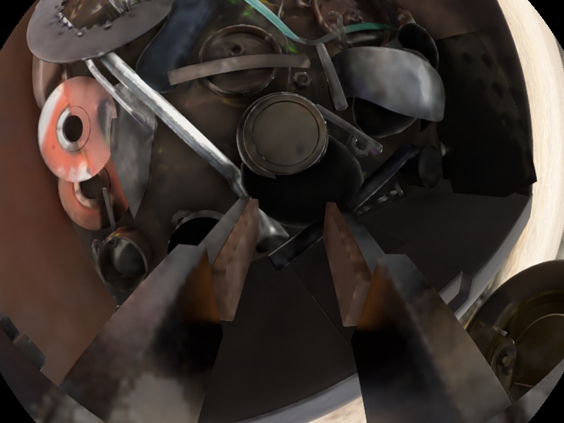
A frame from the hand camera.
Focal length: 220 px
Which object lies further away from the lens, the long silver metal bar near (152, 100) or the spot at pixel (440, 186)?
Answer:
spot at pixel (440, 186)
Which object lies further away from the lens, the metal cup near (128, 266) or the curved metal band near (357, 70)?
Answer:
metal cup
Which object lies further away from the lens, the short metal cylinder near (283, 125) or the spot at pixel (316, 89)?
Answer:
spot at pixel (316, 89)
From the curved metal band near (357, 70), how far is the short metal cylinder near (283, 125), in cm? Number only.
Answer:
4.6
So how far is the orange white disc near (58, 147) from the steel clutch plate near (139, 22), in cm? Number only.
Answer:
7.9
